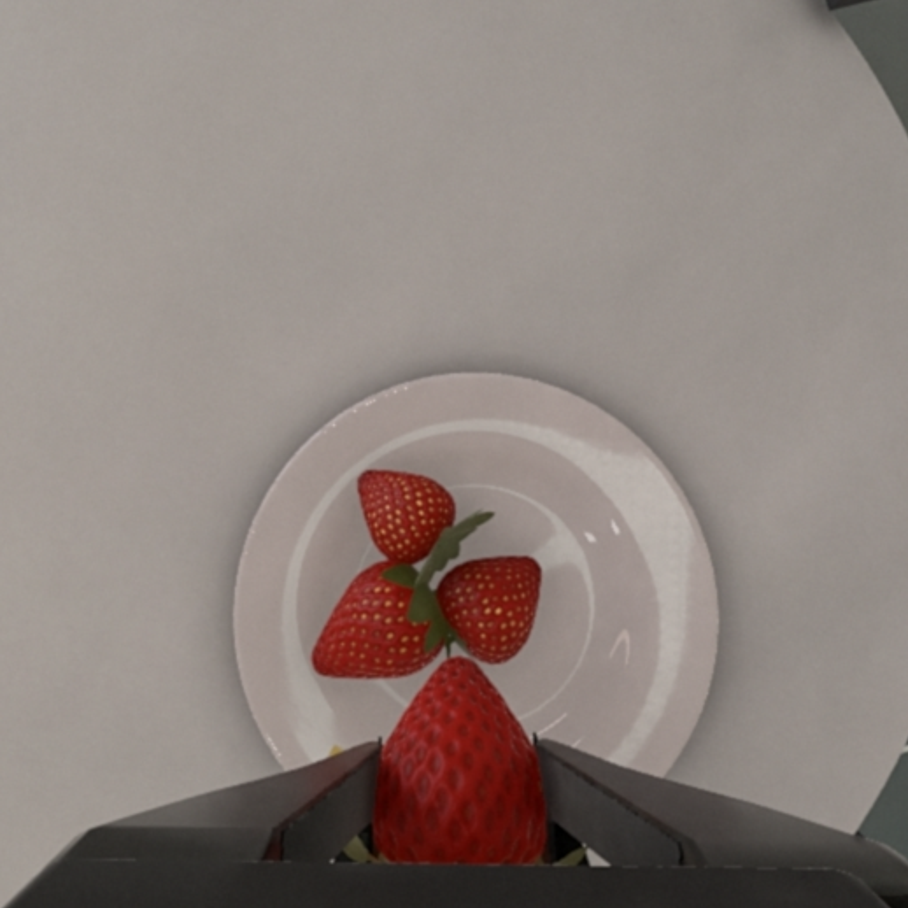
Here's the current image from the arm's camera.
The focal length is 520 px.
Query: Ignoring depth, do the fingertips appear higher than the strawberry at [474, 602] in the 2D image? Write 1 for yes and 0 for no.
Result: 0
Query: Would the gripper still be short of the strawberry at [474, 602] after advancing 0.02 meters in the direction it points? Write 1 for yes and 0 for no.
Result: 1
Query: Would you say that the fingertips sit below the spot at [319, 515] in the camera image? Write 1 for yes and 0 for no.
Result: 1
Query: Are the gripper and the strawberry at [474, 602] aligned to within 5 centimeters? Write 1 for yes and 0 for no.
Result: 1
